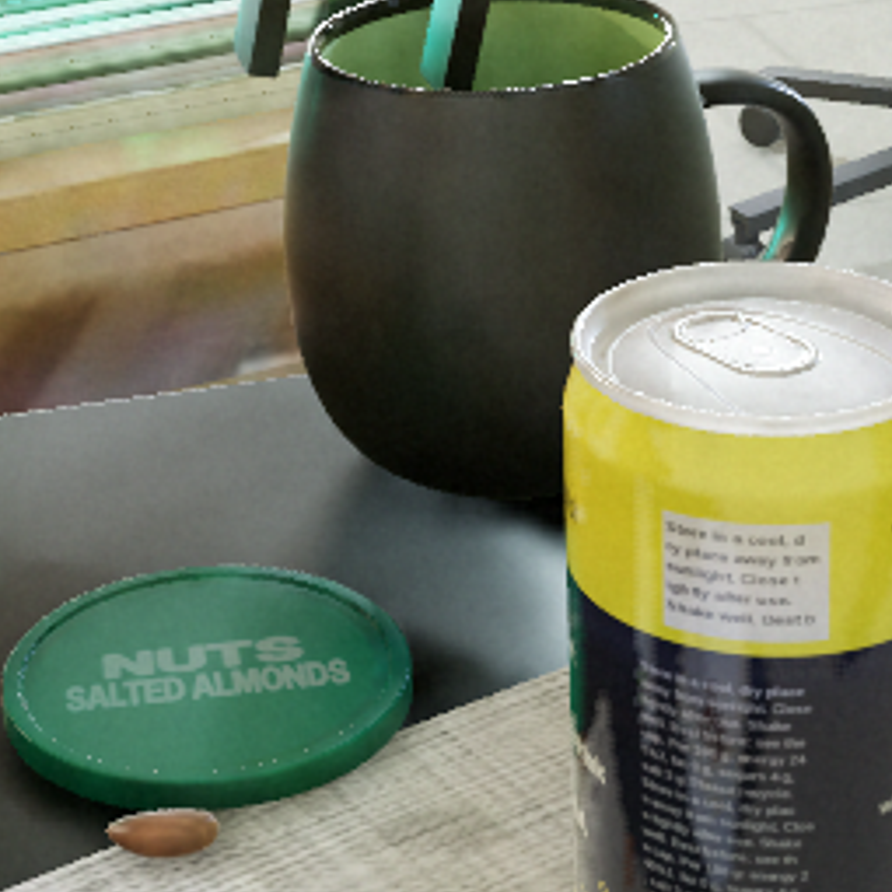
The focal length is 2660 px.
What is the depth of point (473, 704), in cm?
55.7
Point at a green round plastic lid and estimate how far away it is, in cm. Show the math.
Position in the image: (309, 683)
Endpoints: (0, 689), (412, 689)
Size in the image = 412 - 0 = 412 px
Actual size: about 8.7 cm
Distance = focal length * actual size / size in the image = 2660 * 8.7 / 412 = 56.2 cm
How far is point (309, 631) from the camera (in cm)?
57.9
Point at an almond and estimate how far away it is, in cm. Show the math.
Position in the image: (159, 837)
Endpoints: (108, 832), (216, 832)
Size in the image = 216 - 108 = 108 px
Actual size: about 2.2 cm
Distance = focal length * actual size / size in the image = 2660 * 2.2 / 108 = 54.2 cm
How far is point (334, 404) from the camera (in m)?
0.635
